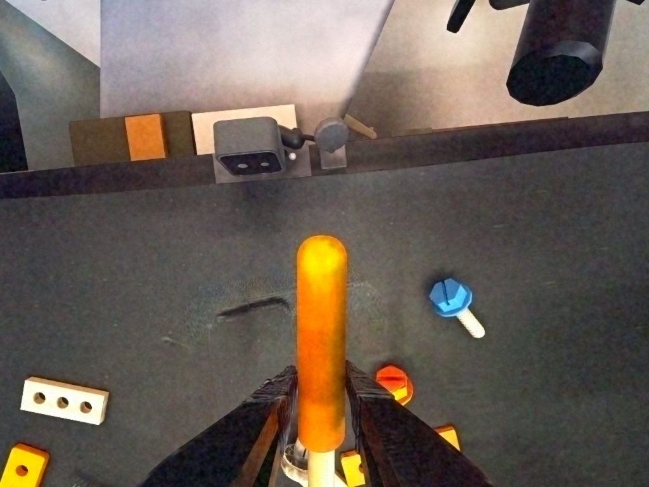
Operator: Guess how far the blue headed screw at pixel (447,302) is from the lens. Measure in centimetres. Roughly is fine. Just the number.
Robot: 22
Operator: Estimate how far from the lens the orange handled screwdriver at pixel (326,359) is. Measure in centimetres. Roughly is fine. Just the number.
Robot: 10
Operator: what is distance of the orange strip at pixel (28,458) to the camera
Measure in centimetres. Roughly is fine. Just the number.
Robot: 24
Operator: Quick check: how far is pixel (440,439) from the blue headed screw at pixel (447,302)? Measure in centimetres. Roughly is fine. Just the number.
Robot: 17
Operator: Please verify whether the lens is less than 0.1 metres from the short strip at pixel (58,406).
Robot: nope
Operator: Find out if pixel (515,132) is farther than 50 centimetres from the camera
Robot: nope
